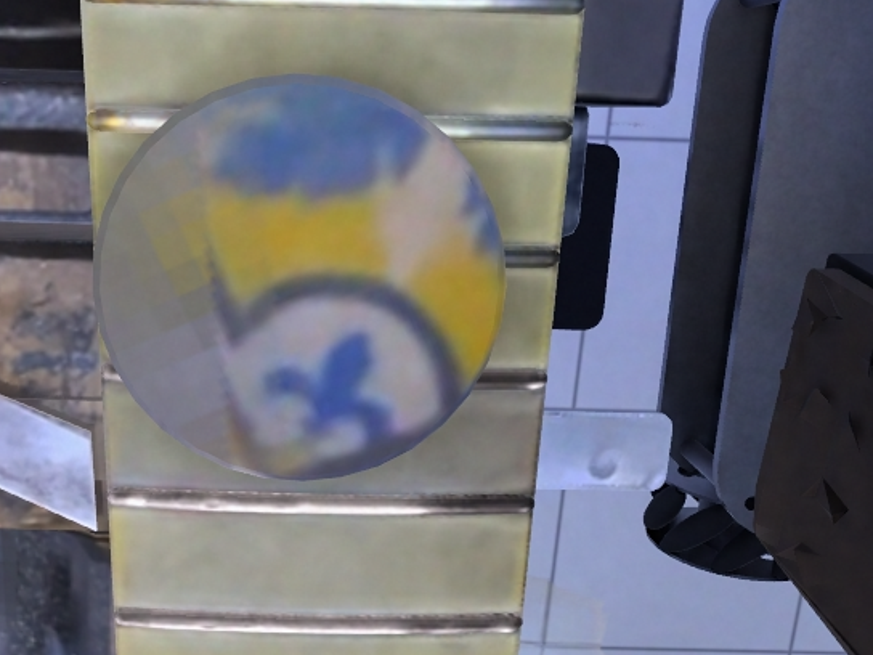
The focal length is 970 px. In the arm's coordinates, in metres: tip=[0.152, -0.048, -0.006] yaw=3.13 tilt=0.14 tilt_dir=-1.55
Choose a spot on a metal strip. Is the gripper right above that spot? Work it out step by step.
Metal strip: at (580, 456)
Spot straight below the gripper: (303, 338)
Gap right in the picture ≈ 0.052 m
Gap up in the picture ≈ -0.038 m
Picture right, in the arm's axes = (cos(yaw), sin(yaw)) = (cos(3.13), sin(3.13)) = (-1.000, 0.012)
Picture up, in the arm's axes = (-sin(yaw), cos(yaw)) = (-0.012, -1.000)
Move = gap right * picture right + gap up * picture up = 0.052 * (-1.000, 0.012) + (-0.038) * (-0.012, -1.000) = (-0.052, 0.039) m
Target = tip + move = (0.152, -0.048) + (-0.052, 0.039) = (0.100, -0.009) m
Distance to move = sqrt((-0.052)^2 + 0.039^2) = 0.065 m
Lined up (within 0.02 m)? 0.065 >= 0.02, so no
